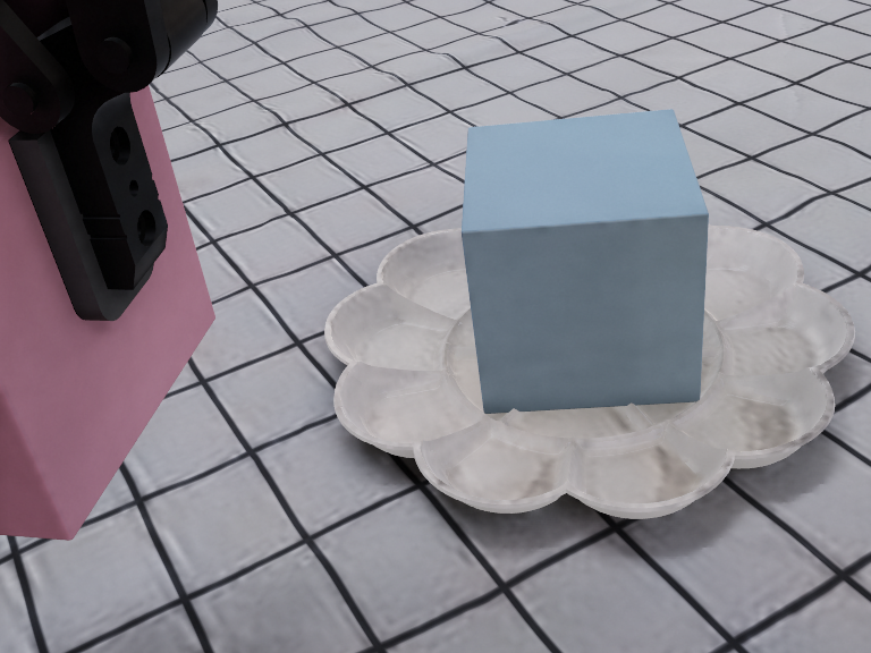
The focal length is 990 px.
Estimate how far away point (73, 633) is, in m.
0.273
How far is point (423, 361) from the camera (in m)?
0.356
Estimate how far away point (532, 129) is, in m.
0.333
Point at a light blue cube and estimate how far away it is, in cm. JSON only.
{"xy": [551, 217], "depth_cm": 28.6}
